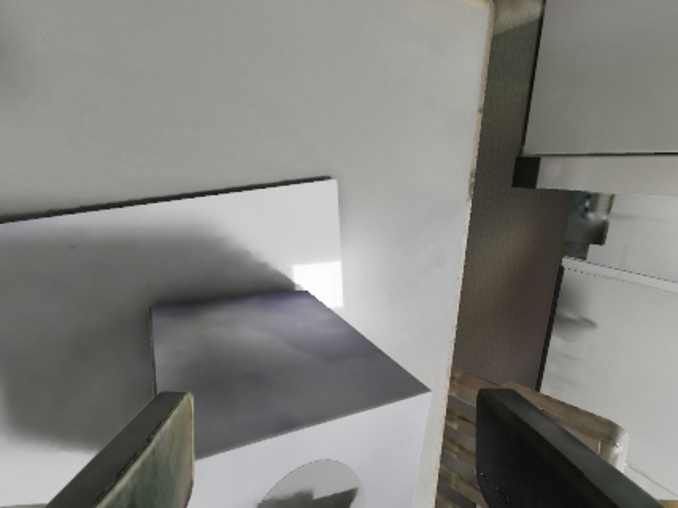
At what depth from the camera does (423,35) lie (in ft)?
0.851

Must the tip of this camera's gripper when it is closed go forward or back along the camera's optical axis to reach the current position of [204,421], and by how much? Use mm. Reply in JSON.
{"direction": "forward", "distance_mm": 39}

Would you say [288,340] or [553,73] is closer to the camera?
[288,340]

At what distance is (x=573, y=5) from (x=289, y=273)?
1.657m

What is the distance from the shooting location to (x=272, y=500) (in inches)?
4.63

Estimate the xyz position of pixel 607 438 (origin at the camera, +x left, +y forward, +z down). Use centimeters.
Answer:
(-23.2, 31.5, 16.2)

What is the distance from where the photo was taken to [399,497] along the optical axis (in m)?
0.157

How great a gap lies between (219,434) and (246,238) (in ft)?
0.435

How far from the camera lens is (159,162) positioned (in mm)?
188

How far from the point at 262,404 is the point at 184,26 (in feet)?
0.646

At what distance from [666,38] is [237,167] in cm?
151.9

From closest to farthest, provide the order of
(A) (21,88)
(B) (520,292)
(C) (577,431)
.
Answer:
(A) (21,88) < (C) (577,431) < (B) (520,292)

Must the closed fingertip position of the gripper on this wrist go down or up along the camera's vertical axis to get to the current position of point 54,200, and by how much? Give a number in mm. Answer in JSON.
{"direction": "up", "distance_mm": 66}

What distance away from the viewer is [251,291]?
0.756 feet

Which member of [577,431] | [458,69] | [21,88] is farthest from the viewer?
[577,431]

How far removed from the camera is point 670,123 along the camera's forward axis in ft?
3.731

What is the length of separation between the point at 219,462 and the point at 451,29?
12.55 inches

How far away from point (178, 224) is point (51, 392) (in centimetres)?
12.0

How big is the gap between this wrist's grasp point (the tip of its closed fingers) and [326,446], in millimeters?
61

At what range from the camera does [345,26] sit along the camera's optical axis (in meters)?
0.226

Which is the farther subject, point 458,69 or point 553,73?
point 553,73

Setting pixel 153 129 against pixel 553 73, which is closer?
pixel 153 129

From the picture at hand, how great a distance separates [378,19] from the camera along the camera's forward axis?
0.237 metres

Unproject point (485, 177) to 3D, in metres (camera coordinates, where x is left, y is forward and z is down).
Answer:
(-0.606, 1.476, -0.324)

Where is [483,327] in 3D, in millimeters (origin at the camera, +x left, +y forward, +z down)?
(-708, 1743, 366)

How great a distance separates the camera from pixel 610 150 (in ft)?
4.180

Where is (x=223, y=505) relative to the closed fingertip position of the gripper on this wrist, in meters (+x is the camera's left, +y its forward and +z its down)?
(0.037, 0.033, 0.044)
